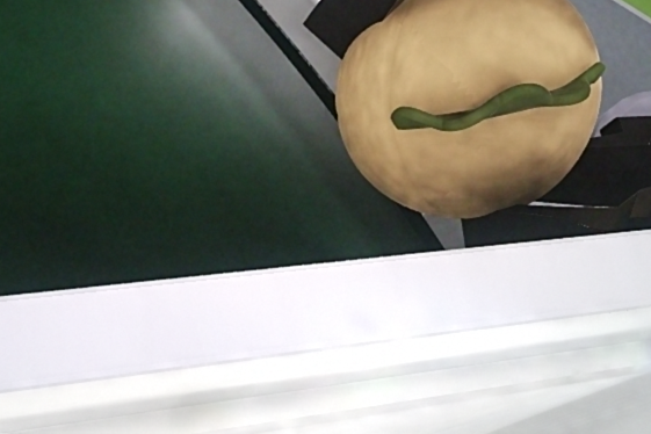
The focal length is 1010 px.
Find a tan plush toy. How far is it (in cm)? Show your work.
Pixel: (432, 88)
Edges: (374, 187), (571, 3)
Size in pixels = sqrt((571 - 374)^2 + (187 - 3)^2) = 270 px
Actual size: about 8.3 cm
Distance from the camera = focal length * actual size / size in pixels = 1010 * 8.3 / 270 = 31.0 cm
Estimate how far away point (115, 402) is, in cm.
14.6
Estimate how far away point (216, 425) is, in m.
0.154
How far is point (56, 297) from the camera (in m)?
0.134
